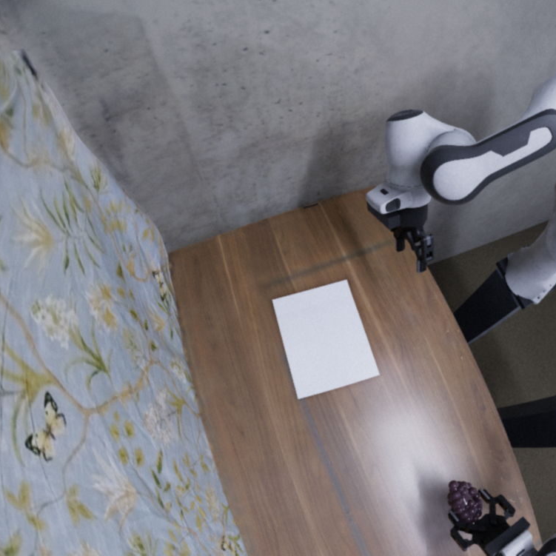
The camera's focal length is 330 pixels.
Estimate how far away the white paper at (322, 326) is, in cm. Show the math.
True size ≈ 27.7 cm
Edge pixels: (312, 289), (339, 387)
Apparent size = √((339 − 312)² + (387 − 289)²) = 102 px
Depth = focal length × true size ÷ apparent size = 330 × 27.7 ÷ 102 = 89.6 cm
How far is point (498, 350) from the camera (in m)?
1.60
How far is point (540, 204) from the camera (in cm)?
167.4
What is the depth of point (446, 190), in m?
0.45
